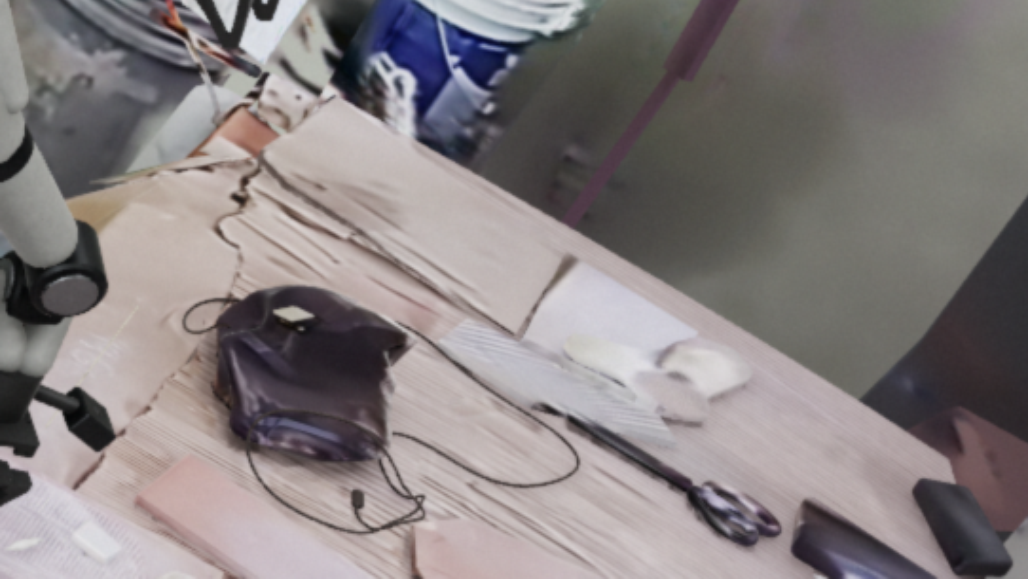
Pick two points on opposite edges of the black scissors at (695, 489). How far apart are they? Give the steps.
Actual span ≈ 22.9 cm
Opposite edges: (575, 408), (767, 537)
Apparent span = √((767 - 575)² + (537 - 408)²) = 231 px
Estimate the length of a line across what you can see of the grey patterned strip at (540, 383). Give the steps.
Actual span ≈ 23.8 cm
Opposite edges: (446, 334), (656, 444)
Apparent span = √((656 - 446)² + (444 - 334)²) = 237 px
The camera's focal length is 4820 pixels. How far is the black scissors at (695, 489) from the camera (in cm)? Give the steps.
Depth = focal length · actual span / apparent span = 4820 · 22.9 / 231 = 477.8 cm
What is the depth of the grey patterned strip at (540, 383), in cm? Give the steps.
Depth = focal length · actual span / apparent span = 4820 · 23.8 / 237 = 484.0 cm
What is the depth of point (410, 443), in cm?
457.8
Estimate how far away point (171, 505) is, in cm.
427.2
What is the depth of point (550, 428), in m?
4.724
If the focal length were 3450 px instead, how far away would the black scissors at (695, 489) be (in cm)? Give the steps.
Depth = focal length · actual span / apparent span = 3450 · 22.9 / 231 = 342.0 cm
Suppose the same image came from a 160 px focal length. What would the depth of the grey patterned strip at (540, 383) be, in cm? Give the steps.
Depth = focal length · actual span / apparent span = 160 · 23.8 / 237 = 16.1 cm
